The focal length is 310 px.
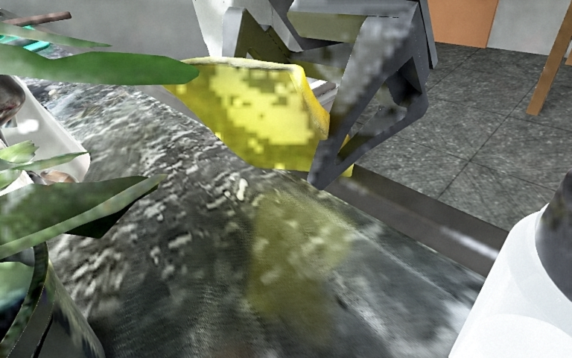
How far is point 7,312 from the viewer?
0.368ft

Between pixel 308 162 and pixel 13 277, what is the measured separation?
0.15m

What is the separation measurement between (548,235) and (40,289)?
0.468 ft

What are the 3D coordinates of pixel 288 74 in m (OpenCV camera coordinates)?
(0.001, -0.035, 0.106)

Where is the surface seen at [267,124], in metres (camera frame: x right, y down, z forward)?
(-0.009, -0.028, 0.163)

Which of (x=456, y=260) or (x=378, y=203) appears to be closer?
(x=456, y=260)

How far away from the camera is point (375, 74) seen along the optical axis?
13.5cm

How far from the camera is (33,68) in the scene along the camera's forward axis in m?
0.08

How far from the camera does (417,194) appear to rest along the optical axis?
0.19 meters

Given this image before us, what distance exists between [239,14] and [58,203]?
14.1 centimetres

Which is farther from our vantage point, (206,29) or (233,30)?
(206,29)

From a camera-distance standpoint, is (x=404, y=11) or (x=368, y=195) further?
(x=368, y=195)

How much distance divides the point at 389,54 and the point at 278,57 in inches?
3.99

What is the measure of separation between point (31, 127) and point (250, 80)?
0.74 meters

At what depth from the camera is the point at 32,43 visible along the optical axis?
2.198 ft

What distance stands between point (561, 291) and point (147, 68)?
0.10 metres

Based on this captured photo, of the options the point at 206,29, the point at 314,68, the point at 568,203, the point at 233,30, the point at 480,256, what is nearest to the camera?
the point at 568,203

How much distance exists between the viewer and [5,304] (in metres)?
0.12

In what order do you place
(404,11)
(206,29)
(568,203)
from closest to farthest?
(568,203), (404,11), (206,29)

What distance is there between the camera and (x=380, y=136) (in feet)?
0.56

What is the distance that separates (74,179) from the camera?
0.47m

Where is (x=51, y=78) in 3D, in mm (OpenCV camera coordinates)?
(-61, -26, 82)

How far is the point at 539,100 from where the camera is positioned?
4.968 ft
